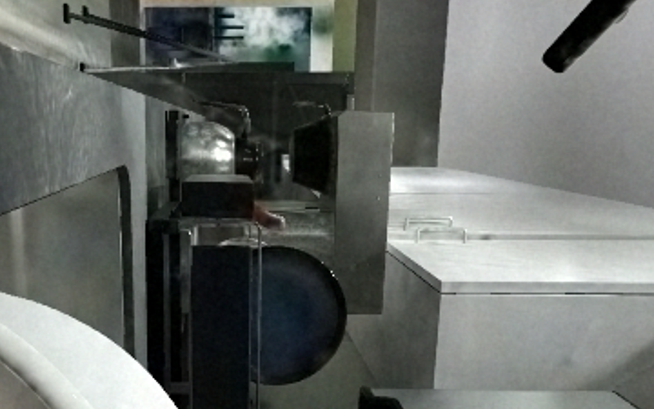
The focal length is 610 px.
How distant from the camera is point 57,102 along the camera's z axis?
0.39m

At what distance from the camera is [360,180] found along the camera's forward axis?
1280 millimetres

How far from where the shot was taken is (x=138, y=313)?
0.77 meters

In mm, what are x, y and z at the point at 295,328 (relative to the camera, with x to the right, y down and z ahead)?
(-54, 190, 922)

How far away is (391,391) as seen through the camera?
2.982ft

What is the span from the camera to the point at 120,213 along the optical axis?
0.71 meters

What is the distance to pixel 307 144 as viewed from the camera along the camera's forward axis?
1.30 m

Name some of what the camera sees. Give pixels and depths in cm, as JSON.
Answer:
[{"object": "coffee jug", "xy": [202, 140], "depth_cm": 124.8}, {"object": "small black box", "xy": [238, 191], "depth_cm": 86.4}, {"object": "black rectangular box", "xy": [229, 364], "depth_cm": 87.3}]

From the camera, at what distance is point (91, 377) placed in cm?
9.0

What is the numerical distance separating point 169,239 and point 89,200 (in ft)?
1.55

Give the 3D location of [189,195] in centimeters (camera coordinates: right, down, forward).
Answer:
(-20.0, -1.2, 85.2)

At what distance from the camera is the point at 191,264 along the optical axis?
2.793ft
